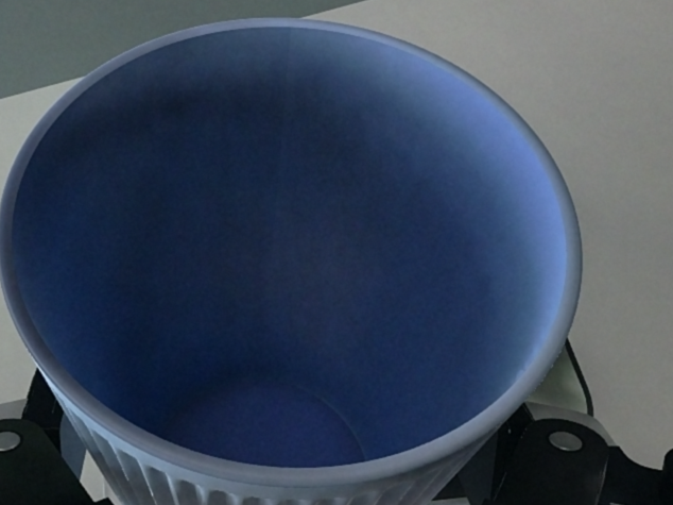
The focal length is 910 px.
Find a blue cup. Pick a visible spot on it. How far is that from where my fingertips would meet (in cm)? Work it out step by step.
Where the fingertips would meet: at (262, 346), depth ~ 18.9 cm
Blue cup: at (259, 211), depth ~ 18.6 cm
Forward = object depth - fingertip depth = 18.6 - 18.9 = -0.3 cm
Right of the fingertips ~ -0.1 cm
Down from the fingertips ~ -2.8 cm
Distance = sqrt(forward**2 + right**2 + down**2) = sqrt((-0.3)**2 + (-0.1)**2 + (-2.8)**2) = 2.8 cm
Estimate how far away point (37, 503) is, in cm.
12.3
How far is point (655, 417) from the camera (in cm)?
29.8
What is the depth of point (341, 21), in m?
0.423
